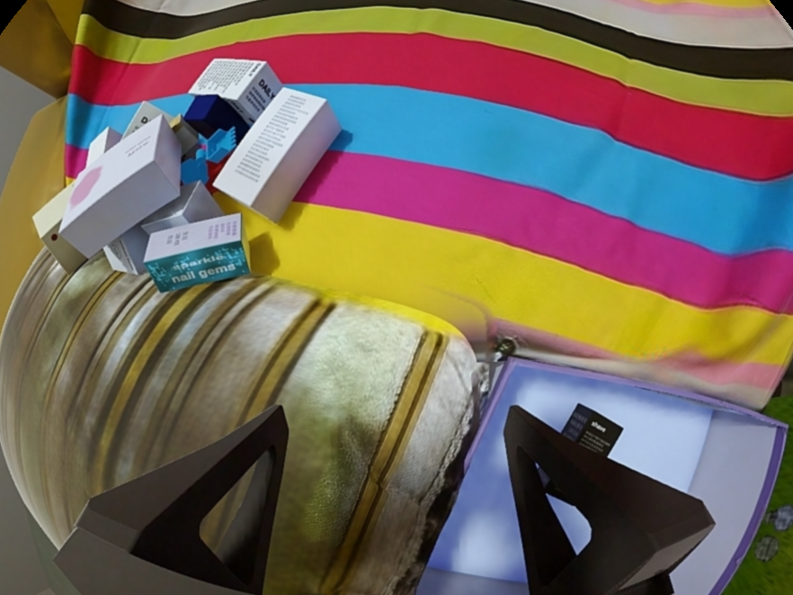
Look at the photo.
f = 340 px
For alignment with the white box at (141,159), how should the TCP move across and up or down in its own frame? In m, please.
left: 0.152 meters, up: 0.104 meters
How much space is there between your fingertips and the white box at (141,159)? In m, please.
0.202 meters
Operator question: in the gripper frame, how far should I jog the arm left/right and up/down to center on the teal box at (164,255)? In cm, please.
left: 14.1 centimeters, up: 4.3 centimeters
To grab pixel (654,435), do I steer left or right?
right
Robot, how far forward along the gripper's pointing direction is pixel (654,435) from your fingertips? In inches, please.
3.9 inches
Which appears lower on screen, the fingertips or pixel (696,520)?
pixel (696,520)
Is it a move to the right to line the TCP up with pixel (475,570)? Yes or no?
yes
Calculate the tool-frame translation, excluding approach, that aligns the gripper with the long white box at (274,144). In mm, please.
left: 77 millimeters, up: 100 millimeters
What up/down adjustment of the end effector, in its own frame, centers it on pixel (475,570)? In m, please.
down: 0.287 meters
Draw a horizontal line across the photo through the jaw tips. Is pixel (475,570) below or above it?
below
